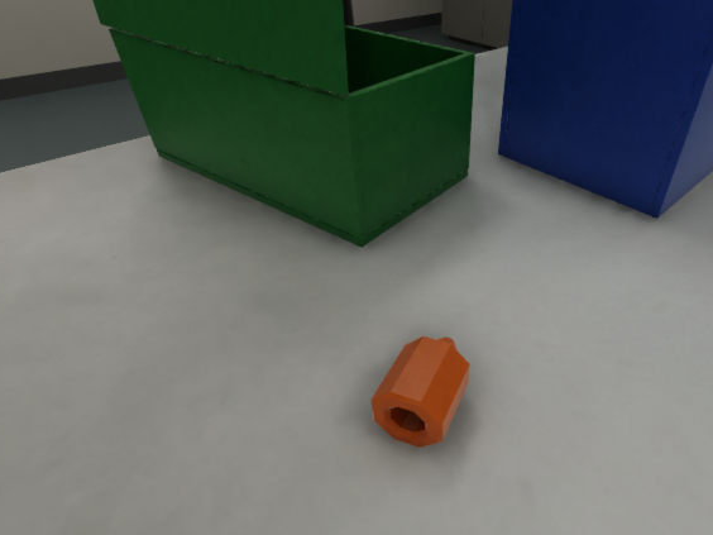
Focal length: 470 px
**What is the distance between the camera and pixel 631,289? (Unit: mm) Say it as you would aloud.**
one hundred ninety millimetres

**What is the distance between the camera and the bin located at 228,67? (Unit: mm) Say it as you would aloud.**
two hundred thirty-four millimetres

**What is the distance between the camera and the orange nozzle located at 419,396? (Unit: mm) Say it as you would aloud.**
one hundred thirty-two millimetres

